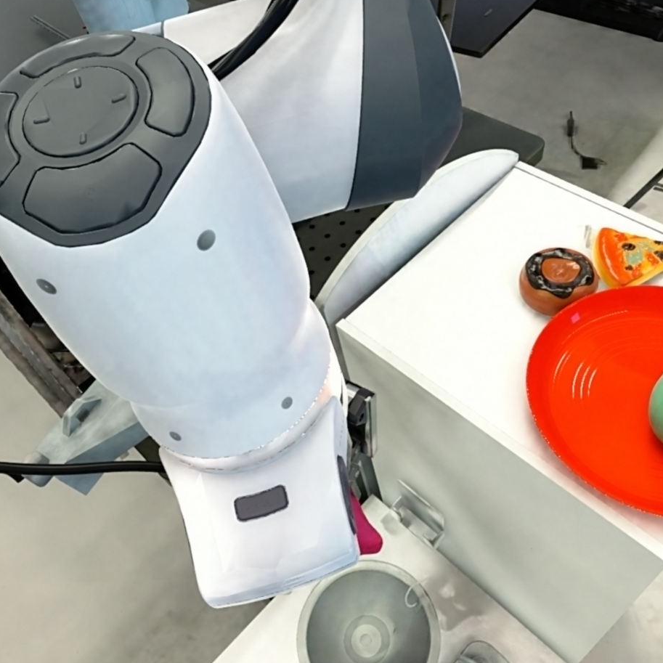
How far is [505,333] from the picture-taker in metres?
0.490

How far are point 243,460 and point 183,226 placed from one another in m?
0.118

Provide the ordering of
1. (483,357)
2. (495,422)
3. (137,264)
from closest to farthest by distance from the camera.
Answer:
(137,264)
(495,422)
(483,357)

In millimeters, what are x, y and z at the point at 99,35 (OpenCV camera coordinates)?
(-67, -86, 185)

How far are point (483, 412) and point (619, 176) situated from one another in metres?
1.516

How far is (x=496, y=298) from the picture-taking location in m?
0.512

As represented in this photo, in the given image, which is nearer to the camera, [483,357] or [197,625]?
[483,357]

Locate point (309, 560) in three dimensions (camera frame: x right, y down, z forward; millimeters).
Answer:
(-8, 88, 246)

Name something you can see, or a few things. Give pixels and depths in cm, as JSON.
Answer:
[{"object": "orange pizza slice toy", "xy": [629, 253], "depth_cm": 49.7}, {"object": "brown round donut toy", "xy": [569, 282], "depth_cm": 47.8}]

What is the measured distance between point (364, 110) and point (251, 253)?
88 mm

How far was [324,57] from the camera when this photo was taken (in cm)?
23.4

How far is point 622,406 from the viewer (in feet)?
1.424

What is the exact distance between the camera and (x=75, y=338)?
19.0 centimetres

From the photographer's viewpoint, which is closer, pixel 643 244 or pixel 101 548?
pixel 643 244

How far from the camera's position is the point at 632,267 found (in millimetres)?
489

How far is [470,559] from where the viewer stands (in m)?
0.700

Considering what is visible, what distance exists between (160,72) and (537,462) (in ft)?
1.148

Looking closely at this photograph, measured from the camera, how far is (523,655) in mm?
688
